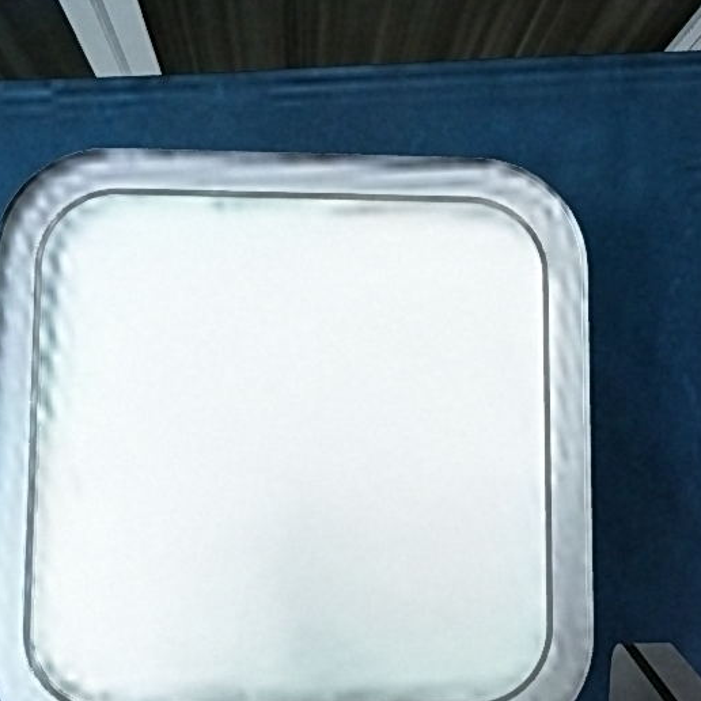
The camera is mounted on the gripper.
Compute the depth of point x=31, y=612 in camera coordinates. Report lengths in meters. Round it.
0.24
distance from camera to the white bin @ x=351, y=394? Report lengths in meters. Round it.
0.25
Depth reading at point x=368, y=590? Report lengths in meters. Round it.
0.25
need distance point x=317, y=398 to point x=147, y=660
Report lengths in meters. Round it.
0.07
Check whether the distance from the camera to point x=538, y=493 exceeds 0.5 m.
no
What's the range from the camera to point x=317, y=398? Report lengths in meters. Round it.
0.25
